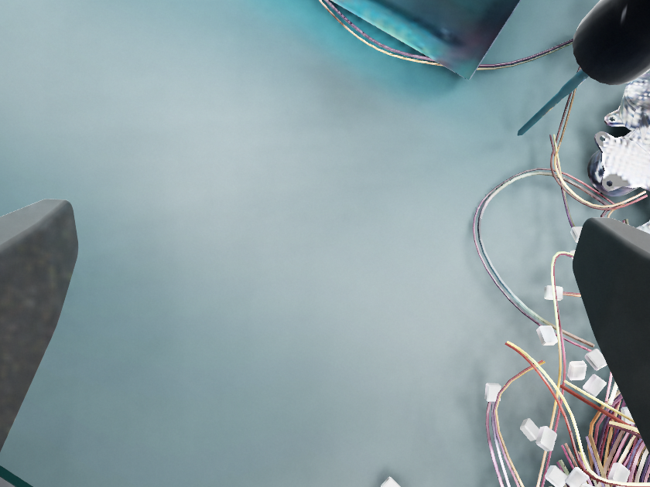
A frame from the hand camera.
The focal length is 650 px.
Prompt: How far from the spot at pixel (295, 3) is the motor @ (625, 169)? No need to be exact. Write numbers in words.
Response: seventeen centimetres

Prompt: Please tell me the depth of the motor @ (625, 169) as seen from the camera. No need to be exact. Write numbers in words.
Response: twenty-nine centimetres

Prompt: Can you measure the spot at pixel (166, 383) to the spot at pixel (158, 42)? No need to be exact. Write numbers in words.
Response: sixteen centimetres

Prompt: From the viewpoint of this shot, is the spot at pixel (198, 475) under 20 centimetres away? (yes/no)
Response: no

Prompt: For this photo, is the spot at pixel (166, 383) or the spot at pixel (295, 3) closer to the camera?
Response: the spot at pixel (166, 383)

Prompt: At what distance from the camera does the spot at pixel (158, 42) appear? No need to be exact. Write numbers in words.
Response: thirty centimetres

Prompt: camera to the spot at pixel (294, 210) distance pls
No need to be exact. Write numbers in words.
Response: twenty-nine centimetres

